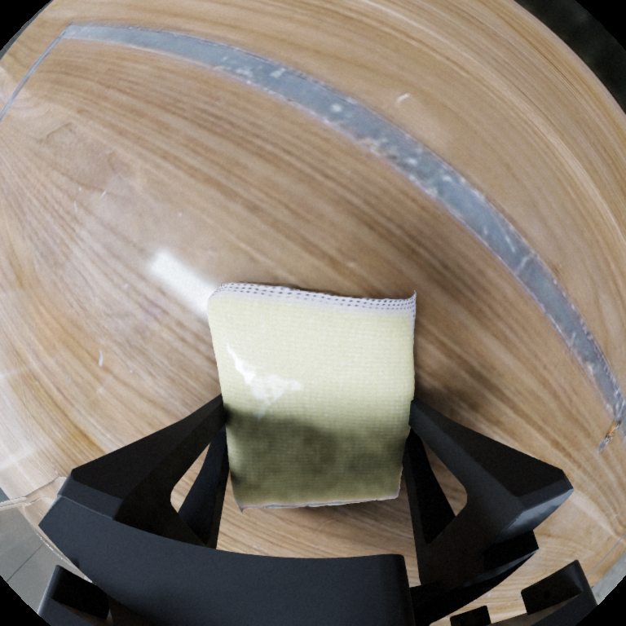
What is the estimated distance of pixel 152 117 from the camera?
0.105 metres

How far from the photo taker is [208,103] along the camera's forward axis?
0.104 m

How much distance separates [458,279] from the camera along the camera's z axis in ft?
0.367

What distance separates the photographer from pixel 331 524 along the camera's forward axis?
4.81 inches

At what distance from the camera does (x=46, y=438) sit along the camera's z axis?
12.0 centimetres

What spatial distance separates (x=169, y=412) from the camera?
0.117m

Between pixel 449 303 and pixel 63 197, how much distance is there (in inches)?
8.37

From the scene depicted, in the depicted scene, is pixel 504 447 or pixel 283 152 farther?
pixel 283 152

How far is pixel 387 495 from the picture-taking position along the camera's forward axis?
0.106 m

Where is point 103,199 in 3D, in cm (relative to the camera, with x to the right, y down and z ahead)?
(-10.8, -5.8, 10.8)

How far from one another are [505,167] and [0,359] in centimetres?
35.4

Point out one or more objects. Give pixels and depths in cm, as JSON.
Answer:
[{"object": "yellow sponge", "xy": [320, 372], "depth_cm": 9.3}]

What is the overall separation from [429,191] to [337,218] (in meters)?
0.044

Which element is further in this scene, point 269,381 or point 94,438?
point 94,438

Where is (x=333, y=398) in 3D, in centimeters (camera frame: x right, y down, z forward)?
(0.7, 3.0, 9.4)

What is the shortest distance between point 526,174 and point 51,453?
1.143 feet

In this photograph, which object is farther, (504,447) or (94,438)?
(94,438)

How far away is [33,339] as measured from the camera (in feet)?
0.374
